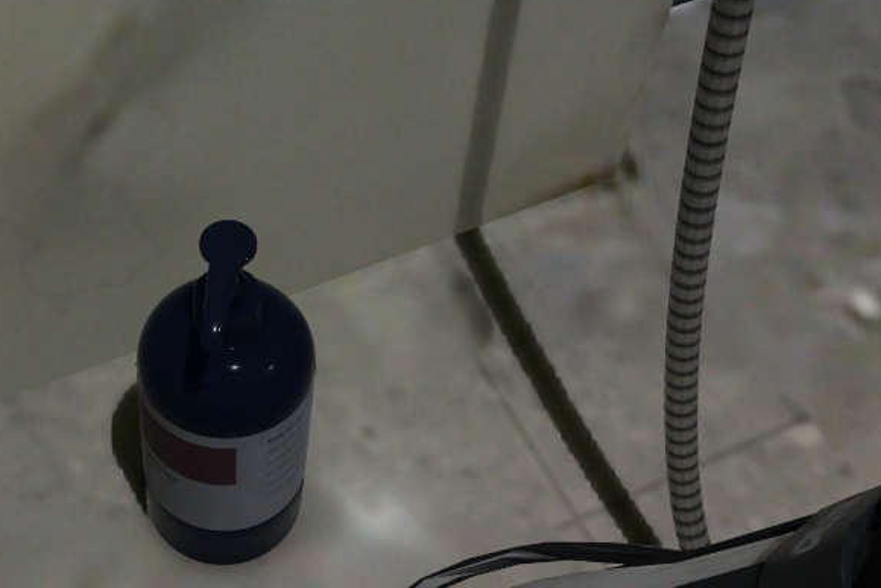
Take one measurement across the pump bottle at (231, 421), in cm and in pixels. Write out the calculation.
Real size ≈ 6.9 cm
Endpoints: (139, 419), (309, 423)
Size in pixels = sqrt((309 - 139)^2 + (423 - 419)^2) = 170 px
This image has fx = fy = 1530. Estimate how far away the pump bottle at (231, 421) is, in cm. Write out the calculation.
Depth = focal length * real size / size in pixels = 1530 * 6.9 / 170 = 62.1 cm
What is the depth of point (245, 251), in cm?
54.8
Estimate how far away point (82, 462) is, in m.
0.71
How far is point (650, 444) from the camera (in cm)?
74.6
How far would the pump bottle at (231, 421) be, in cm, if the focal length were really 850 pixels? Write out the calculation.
Depth = focal length * real size / size in pixels = 850 * 6.9 / 170 = 34.5 cm
